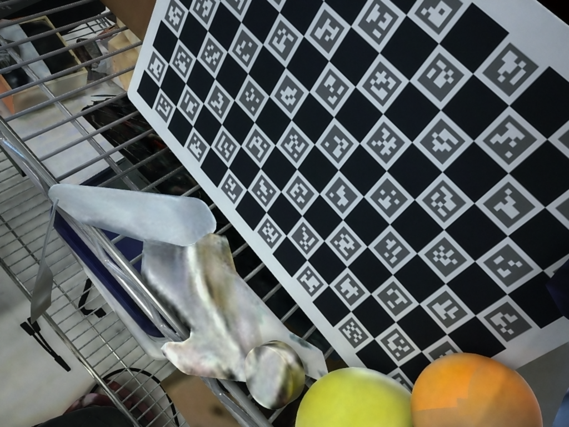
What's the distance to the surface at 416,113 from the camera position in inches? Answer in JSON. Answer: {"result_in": 8.4}
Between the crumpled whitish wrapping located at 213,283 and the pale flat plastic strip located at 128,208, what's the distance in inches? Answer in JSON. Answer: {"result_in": 3.2}
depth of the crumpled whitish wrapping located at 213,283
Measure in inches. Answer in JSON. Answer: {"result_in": 12.1}
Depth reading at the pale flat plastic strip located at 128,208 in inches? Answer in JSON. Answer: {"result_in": 12.5}
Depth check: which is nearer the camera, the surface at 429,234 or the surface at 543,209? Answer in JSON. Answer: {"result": "surface at 543,209"}
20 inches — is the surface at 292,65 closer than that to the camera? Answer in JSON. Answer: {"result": true}
